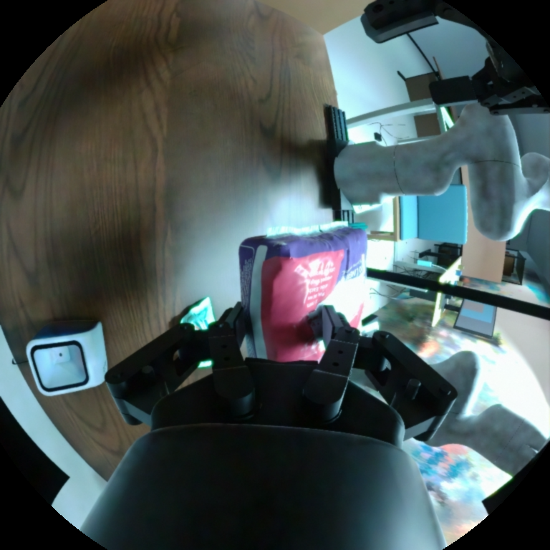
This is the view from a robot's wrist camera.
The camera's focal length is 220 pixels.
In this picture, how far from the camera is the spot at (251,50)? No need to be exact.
31 centimetres
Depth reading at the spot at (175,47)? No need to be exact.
23 centimetres
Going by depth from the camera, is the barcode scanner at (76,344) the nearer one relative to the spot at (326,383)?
no
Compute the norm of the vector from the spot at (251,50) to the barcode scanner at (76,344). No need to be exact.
63 centimetres
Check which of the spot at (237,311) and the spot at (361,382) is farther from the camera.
the spot at (361,382)
